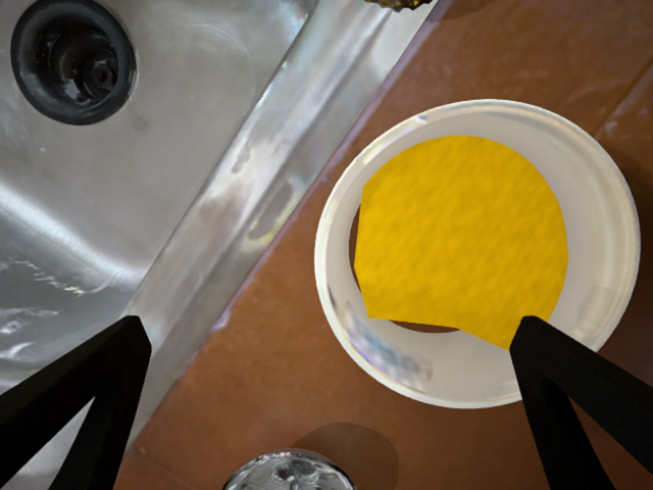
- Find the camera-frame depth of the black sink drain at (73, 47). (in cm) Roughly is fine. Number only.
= 37
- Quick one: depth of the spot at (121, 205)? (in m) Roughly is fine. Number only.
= 0.36
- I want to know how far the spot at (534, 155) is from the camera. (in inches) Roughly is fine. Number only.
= 6
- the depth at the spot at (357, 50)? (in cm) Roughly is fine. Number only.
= 19
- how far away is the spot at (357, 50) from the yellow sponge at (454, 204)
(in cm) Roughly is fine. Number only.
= 10
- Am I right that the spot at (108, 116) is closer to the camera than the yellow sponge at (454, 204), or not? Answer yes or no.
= no
